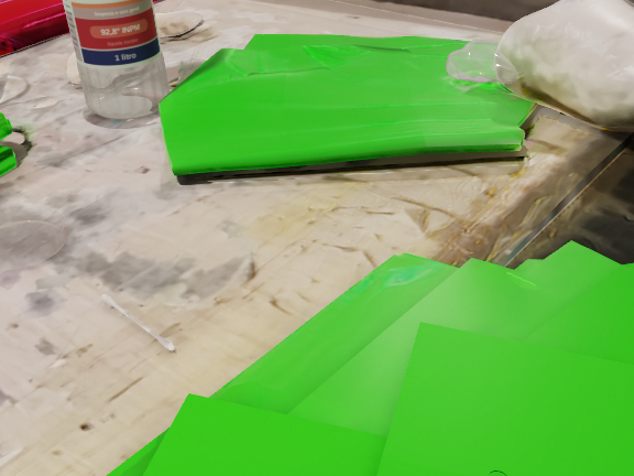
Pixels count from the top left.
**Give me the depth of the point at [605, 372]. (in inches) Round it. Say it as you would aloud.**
eighteen inches

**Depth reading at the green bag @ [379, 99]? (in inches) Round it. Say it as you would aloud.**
twenty-nine inches

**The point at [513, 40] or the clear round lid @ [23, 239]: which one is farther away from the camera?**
the point at [513, 40]

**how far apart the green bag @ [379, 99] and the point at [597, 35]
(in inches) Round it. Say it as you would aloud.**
eight inches

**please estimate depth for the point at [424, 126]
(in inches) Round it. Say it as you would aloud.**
twenty-seven inches

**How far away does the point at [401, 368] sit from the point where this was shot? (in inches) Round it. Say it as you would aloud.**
eighteen inches

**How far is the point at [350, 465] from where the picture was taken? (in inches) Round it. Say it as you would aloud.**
fifteen inches

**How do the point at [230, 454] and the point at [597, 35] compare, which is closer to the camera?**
the point at [230, 454]

